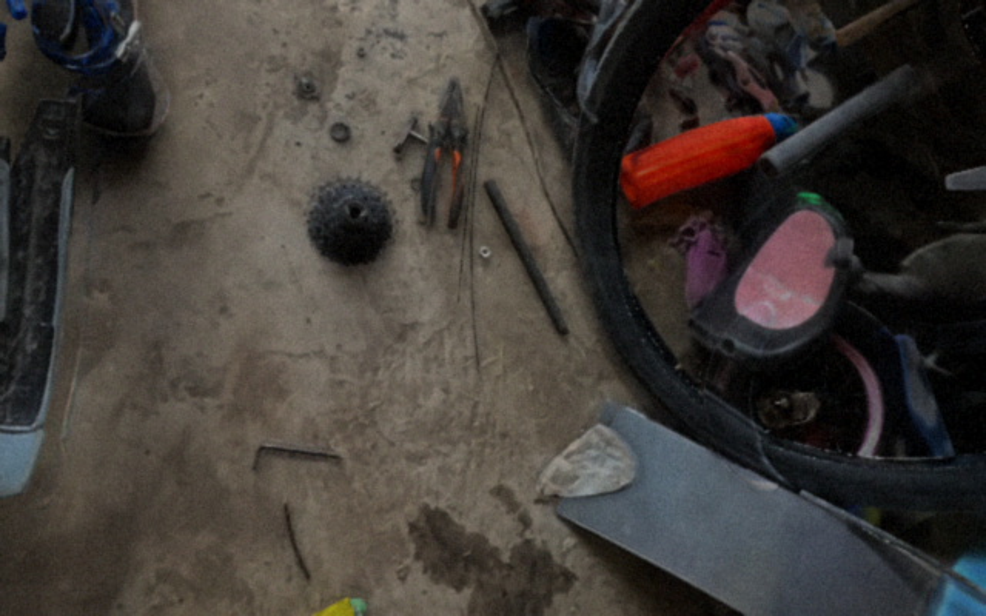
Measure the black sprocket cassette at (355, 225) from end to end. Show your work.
Actual span ≈ 9.8 cm
Edge pixels: (310, 218), (390, 232)
Span in pixels = √((390 - 310)² + (232 - 218)²) = 81 px
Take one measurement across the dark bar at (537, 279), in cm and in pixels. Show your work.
Actual span ≈ 22.4 cm
Edge pixels: (487, 180), (565, 334)
Span in pixels = √((565 - 487)² + (334 - 180)²) = 173 px
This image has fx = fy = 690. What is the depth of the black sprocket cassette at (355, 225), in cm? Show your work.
Depth = focal length × actual span / span in pixels = 690 × 9.8 / 81 = 83.5 cm
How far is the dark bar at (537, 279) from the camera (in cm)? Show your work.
Depth = focal length × actual span / span in pixels = 690 × 22.4 / 173 = 89.3 cm
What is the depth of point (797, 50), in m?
1.09
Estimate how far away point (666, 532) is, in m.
0.86
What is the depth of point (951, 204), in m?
1.14
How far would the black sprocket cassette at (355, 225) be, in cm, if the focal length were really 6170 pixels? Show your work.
Depth = focal length × actual span / span in pixels = 6170 × 9.8 / 81 = 746.5 cm
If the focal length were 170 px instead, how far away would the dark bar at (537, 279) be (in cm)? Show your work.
Depth = focal length × actual span / span in pixels = 170 × 22.4 / 173 = 22.0 cm
